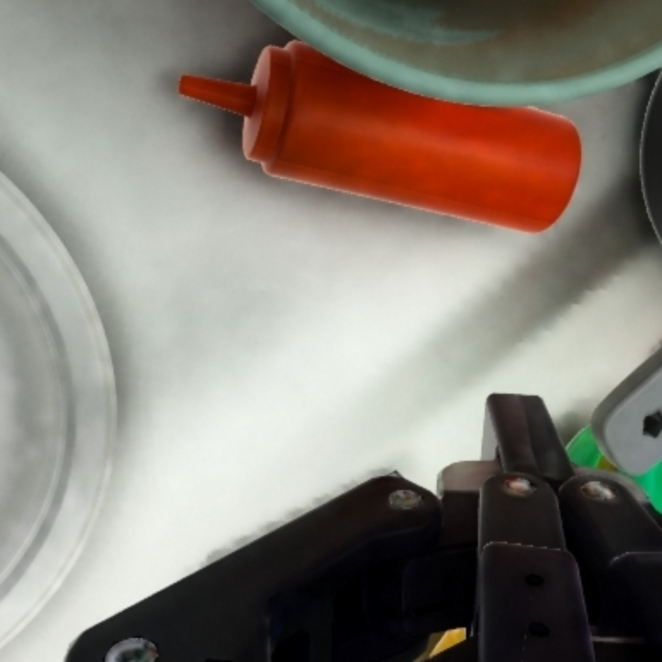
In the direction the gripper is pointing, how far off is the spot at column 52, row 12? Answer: 74 mm.
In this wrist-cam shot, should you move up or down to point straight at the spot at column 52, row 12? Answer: Up.
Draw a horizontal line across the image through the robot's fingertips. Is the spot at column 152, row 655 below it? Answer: Yes.
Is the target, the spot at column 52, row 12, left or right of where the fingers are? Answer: Left.
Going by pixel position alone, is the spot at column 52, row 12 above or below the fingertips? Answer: Above.
